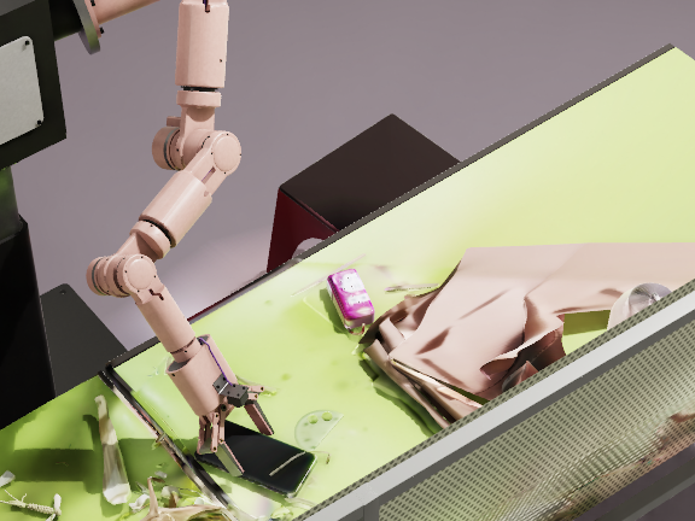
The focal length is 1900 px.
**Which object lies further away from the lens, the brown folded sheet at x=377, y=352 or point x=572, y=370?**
The brown folded sheet at x=377, y=352

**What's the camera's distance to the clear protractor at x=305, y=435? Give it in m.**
2.80 meters

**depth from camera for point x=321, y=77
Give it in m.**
4.59 meters

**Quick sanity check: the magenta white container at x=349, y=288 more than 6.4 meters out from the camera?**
No

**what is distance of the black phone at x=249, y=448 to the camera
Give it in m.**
2.77 meters

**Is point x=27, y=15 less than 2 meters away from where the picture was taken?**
No

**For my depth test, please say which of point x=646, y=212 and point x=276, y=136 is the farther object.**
Point x=276, y=136

